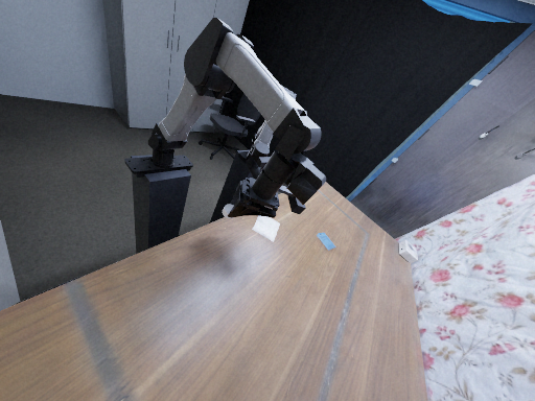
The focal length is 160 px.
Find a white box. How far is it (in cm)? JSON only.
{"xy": [410, 256], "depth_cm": 90.3}
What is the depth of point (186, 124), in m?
0.447
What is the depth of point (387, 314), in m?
0.575
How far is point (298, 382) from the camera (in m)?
0.337
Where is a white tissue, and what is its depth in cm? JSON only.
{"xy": [262, 223], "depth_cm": 61.1}
